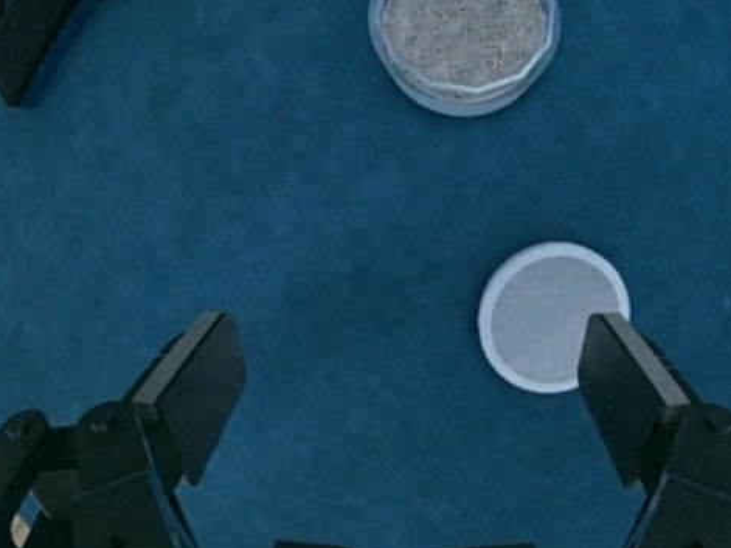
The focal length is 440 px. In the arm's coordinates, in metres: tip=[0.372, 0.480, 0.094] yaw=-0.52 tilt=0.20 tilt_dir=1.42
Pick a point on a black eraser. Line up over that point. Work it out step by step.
Black eraser: at (55, 16)
Spot straight below the gripper: (424, 279)
Offset right in the image ≈ -0.172 m
Offset up in the image ≈ 0.129 m
Image right, in the arm's axes = (cos(yaw), sin(yaw)) = (cos(-0.52), sin(-0.52)) = (0.868, -0.497)
Image up, in the arm's axes = (-sin(yaw), cos(yaw)) = (0.497, 0.868)
Move = offset right * image right + offset up * image up = -0.172 * (0.868, -0.497) + 0.129 * (0.497, 0.868) = (-0.085, 0.197) m
New position = tip + move = (0.372, 0.480) + (-0.085, 0.197) = (0.287, 0.677) m
Distance to move = sqrt((-0.085)^2 + 0.197^2) = 0.215 m
Lined up to begin with (within 0.02 m)? 0.215 >= 0.02, so no
